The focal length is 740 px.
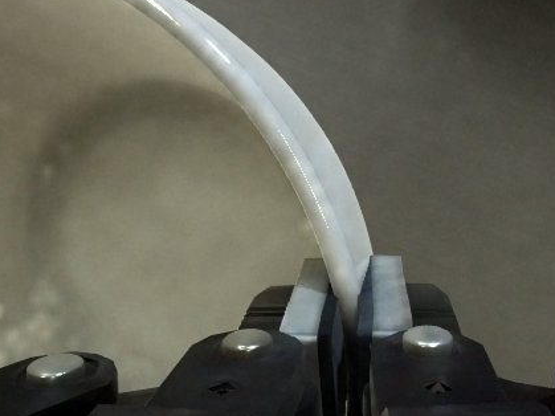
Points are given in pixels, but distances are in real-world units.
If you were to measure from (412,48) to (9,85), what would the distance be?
5.50 inches

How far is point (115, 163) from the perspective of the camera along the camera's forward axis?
189 millimetres

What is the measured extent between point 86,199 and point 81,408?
127mm

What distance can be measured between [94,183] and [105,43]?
0.147 ft

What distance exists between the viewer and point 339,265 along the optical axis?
99 millimetres

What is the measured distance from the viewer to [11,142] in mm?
184

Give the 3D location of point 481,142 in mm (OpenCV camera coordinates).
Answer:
(72, -23, 257)

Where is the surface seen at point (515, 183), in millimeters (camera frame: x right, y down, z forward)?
(85, -9, 256)

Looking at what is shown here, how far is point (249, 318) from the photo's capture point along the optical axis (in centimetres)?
10.2

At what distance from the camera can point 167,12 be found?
100mm

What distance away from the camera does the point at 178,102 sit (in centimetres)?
17.9

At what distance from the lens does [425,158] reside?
26.5cm

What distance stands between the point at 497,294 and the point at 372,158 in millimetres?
68

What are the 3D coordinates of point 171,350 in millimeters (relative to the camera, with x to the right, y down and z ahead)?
(-26, 36, 194)

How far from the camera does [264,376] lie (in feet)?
0.237

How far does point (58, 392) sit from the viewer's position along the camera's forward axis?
7.2 cm

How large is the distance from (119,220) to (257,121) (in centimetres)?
10.1
